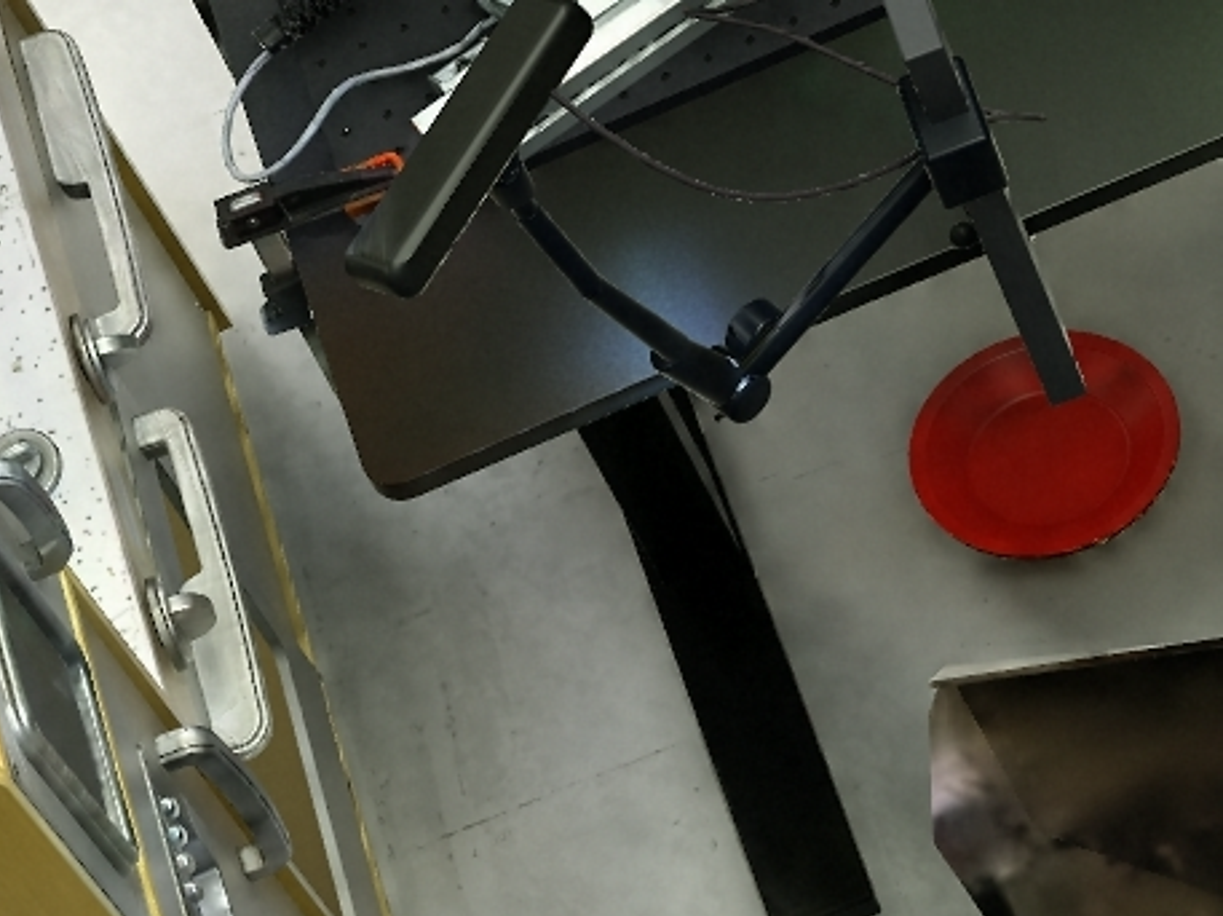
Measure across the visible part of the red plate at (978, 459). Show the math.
True size ≈ 17.5 cm
Edges: (910, 459), (1179, 429)
Apparent size = √((1179 − 910)² + (459 − 429)²) = 271 px
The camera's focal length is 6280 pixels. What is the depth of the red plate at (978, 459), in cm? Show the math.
Depth = focal length × true size / apparent size = 6280 × 17.5 / 271 = 405.5 cm
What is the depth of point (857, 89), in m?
3.414
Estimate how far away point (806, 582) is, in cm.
409.9
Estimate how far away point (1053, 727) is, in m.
3.392
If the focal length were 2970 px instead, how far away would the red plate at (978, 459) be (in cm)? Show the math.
Depth = focal length × true size / apparent size = 2970 × 17.5 / 271 = 191.8 cm
